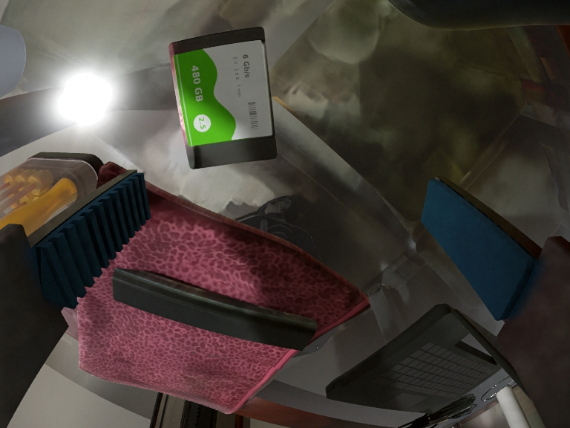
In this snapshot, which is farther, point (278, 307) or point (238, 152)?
point (278, 307)

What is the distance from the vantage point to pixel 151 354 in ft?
1.04

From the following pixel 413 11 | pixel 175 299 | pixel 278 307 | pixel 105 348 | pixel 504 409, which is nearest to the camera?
pixel 413 11

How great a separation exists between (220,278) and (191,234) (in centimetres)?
6.1

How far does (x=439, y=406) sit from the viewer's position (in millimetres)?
443

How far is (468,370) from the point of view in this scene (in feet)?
1.21

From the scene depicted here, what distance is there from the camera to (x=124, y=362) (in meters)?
0.32

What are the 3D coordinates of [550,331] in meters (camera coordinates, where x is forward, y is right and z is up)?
(0.032, 0.049, -0.021)

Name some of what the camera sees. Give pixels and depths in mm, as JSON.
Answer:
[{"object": "black laptop battery", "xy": [190, 309], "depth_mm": 246}, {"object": "white paper towel roll", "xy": [507, 392], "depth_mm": 492}]

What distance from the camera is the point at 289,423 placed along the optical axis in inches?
18.27

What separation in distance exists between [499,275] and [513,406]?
0.85m

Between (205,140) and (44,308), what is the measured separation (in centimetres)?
17.7

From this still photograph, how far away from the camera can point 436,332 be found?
0.30m

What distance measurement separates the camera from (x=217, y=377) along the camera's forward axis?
1.121ft

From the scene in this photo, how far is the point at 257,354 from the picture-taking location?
32.5 cm

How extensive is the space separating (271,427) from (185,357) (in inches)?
60.39

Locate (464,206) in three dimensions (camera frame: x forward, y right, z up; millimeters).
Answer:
(63, 46, 2)

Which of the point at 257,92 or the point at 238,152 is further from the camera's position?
the point at 238,152
